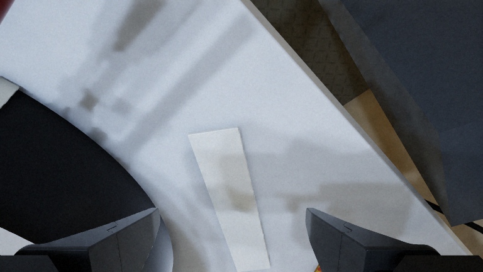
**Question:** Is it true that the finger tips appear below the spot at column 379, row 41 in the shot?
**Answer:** yes

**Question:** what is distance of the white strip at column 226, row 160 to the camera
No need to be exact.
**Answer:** 26 centimeters

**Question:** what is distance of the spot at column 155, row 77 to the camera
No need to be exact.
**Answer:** 22 centimeters

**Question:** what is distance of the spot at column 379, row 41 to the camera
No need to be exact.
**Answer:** 37 centimeters

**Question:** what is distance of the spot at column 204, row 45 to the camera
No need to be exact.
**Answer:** 20 centimeters

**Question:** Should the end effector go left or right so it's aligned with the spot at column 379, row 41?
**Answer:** right

